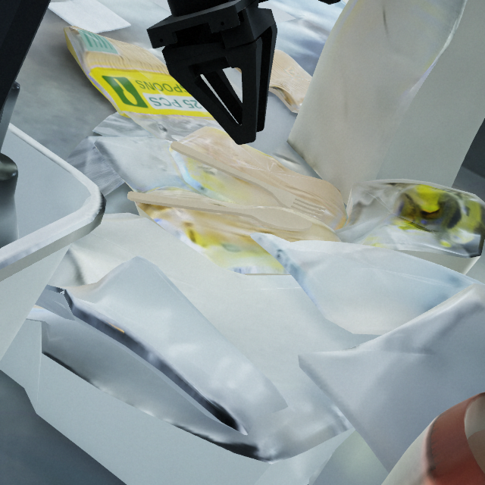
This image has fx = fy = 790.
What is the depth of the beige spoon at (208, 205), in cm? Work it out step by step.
Real span ≈ 12.5 cm
Opposite edges: (135, 191), (312, 225)
Apparent span = √((312 − 135)² + (225 − 191)²) = 180 px
Depth = focal length × real span / apparent span = 790 × 12.5 / 180 = 54.9 cm
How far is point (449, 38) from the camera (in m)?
0.59
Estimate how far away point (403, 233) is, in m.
0.56
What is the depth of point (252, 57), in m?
0.54
